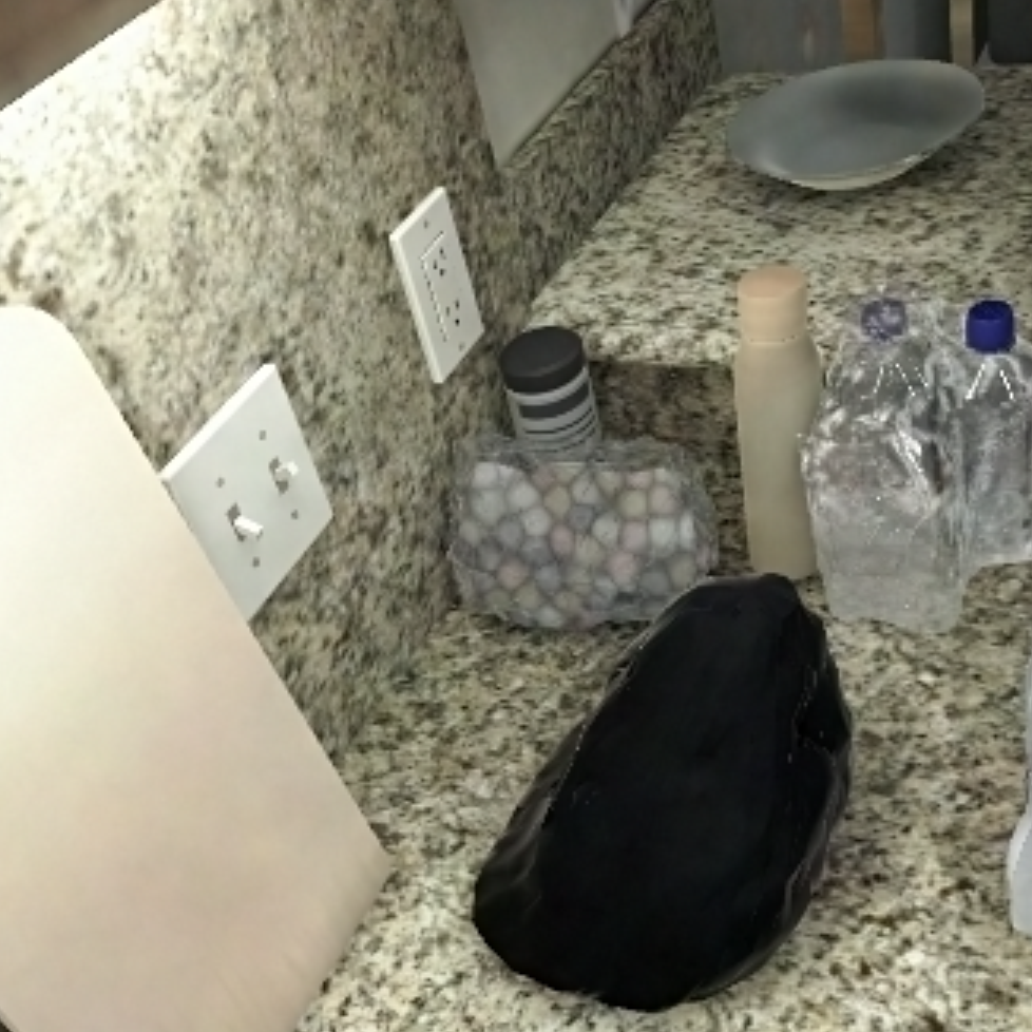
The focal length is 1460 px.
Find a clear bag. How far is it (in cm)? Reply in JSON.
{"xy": [552, 539], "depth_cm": 98.2}
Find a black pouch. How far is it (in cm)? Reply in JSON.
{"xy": [679, 846], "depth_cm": 77.4}
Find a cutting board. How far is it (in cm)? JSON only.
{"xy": [23, 568], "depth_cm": 68.7}
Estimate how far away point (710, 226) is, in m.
1.22
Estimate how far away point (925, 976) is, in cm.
78.5
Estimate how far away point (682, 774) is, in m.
0.79
